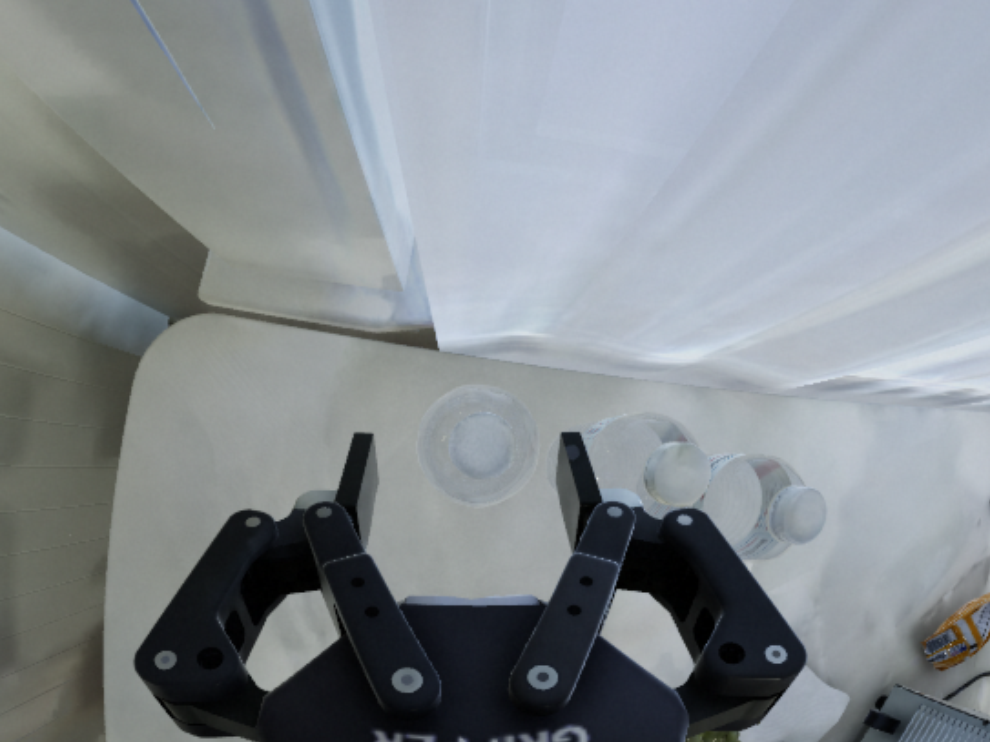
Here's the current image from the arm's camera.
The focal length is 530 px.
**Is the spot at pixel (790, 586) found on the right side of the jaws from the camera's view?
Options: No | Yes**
Yes

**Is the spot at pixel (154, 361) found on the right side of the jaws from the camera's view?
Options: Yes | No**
No

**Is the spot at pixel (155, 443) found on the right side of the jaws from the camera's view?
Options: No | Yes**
No

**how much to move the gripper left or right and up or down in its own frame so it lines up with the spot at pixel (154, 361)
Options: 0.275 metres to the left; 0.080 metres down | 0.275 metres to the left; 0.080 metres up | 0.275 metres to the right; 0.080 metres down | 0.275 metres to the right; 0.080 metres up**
0.275 metres to the left; 0.080 metres down

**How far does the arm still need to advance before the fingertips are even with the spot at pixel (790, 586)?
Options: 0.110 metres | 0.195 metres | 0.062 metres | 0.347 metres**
0.110 metres

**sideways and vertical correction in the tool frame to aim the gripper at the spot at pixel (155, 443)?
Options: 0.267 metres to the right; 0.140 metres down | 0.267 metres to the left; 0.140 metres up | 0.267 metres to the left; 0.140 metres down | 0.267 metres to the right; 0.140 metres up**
0.267 metres to the left; 0.140 metres down

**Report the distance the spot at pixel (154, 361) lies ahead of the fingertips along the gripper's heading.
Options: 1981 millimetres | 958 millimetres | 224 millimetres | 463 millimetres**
224 millimetres

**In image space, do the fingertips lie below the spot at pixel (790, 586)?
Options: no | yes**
no

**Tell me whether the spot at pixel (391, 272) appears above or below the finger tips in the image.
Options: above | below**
above

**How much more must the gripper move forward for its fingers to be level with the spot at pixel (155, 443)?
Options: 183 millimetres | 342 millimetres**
183 millimetres

